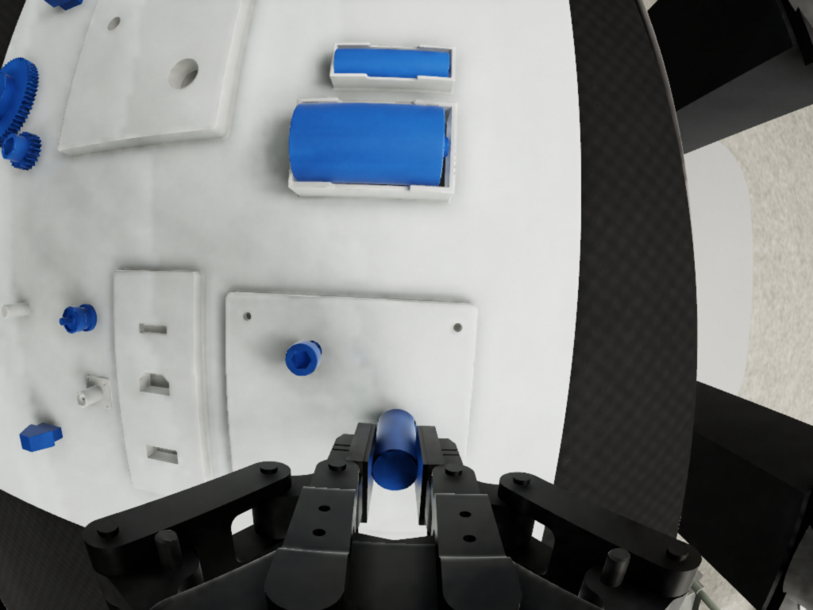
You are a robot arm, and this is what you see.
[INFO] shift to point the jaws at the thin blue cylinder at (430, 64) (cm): right 1, up 16
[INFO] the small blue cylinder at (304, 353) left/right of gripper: left
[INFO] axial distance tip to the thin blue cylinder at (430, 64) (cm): 2
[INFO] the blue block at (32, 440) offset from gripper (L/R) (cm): left 21
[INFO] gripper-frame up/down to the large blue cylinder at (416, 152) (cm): up 11
